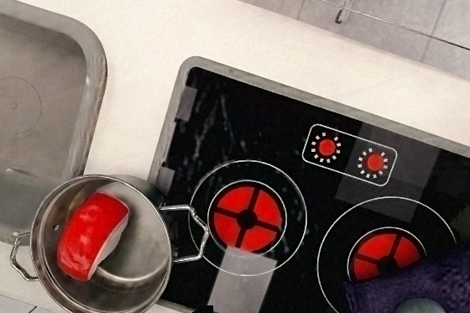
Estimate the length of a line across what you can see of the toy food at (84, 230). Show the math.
True size: about 3.8 cm
Opposite edges: (69, 220), (113, 249)
Apparent size = sqrt((113 - 69)^2 + (249 - 220)^2) = 53 px
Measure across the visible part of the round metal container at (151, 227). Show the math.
True size: about 10.1 cm
Opposite edges: (61, 307), (154, 186)
Apparent size = sqrt((154 - 61)^2 + (307 - 186)^2) = 153 px
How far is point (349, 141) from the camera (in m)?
0.18
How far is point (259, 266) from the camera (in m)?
0.18
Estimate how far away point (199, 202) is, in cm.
18.2
